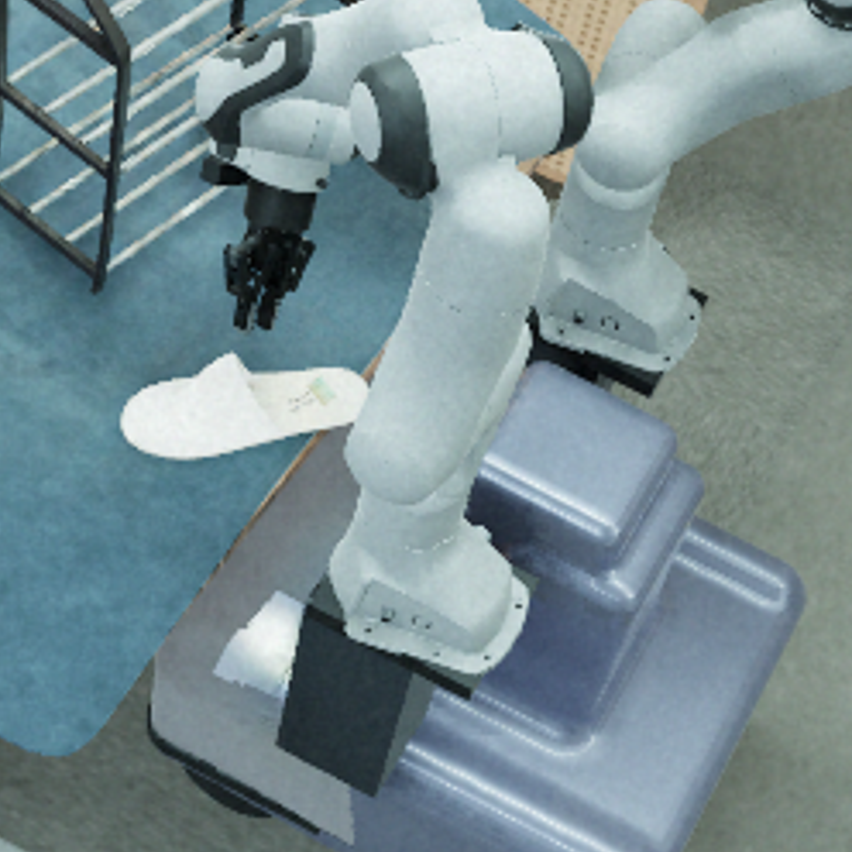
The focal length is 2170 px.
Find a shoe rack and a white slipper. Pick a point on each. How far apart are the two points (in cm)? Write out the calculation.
Shoe rack: pixel (111, 166), depth ≈ 236.2 cm
White slipper: pixel (235, 407), depth ≈ 247.8 cm
Gap across the image ≈ 27.1 cm
Depth gap = 247.8 - 236.2 = 11.6 cm
Total distance = √(gap across the image² + depth gap²) = √(27.1² + 11.6²) = 29.5 cm
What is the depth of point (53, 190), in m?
2.60
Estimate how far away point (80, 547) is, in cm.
237.2
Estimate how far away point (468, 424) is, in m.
2.06
